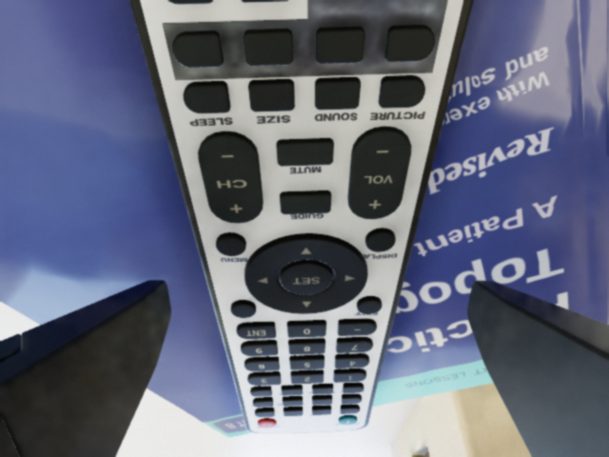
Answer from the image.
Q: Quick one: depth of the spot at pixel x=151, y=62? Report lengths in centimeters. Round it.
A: The camera is 7 cm from the spot at pixel x=151, y=62.
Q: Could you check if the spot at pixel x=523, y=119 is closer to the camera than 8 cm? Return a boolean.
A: False
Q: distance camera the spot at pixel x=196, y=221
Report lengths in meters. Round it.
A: I'd estimate 0.10 m.
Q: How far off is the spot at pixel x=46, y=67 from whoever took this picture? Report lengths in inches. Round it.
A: The spot at pixel x=46, y=67 sits about 4 in away.
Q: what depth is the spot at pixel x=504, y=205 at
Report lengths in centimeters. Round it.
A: 12 cm, roughly.
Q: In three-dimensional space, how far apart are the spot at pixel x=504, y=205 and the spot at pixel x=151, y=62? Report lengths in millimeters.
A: About 96 mm apart.
